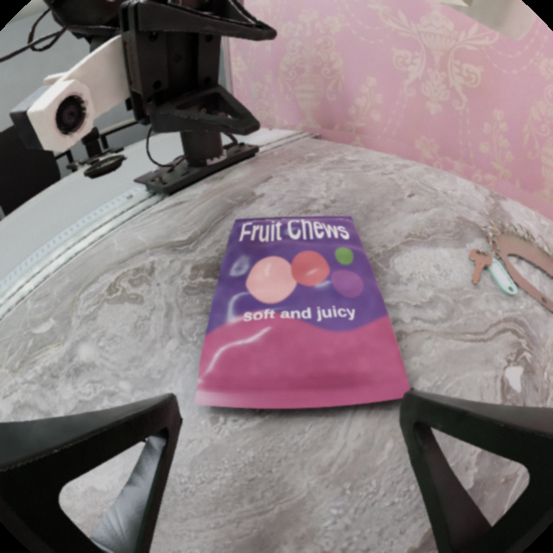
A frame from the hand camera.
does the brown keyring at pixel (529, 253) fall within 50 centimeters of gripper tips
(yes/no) yes
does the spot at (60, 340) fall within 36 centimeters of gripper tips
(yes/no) yes
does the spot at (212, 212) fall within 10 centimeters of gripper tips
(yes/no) no
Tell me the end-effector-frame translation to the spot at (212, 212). 7.3 centimeters left, 8.6 centimeters up and 19.5 centimeters forward
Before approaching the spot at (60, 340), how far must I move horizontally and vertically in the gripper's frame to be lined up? 17.2 centimeters left and 1.4 centimeters down
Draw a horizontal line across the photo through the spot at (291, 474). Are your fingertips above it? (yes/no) yes
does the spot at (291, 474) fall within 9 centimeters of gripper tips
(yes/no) yes
